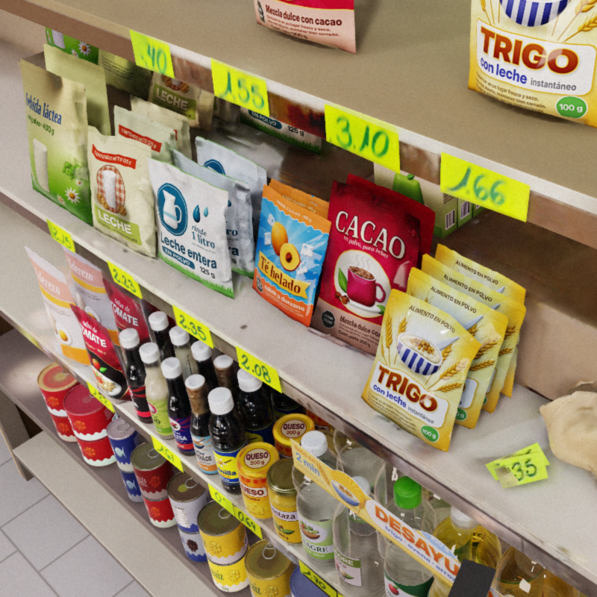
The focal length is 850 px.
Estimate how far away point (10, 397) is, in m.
1.913
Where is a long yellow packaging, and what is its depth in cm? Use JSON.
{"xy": [423, 542], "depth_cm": 68.9}
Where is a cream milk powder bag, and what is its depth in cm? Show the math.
Position in the image: (131, 227)
Opposite edges: (118, 135), (123, 244)
Size in pixels = √((123 − 118)² + (244 − 135)²) = 109 px
Real size ≈ 14.3 cm
Depth = focal length × real size ÷ size in pixels = 850 × 14.3 ÷ 109 = 111.5 cm
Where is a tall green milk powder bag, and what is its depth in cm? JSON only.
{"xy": [51, 172], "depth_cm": 112.6}
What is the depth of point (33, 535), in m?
2.157
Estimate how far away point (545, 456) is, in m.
0.755
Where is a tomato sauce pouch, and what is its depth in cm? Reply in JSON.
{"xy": [103, 357], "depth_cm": 129.2}
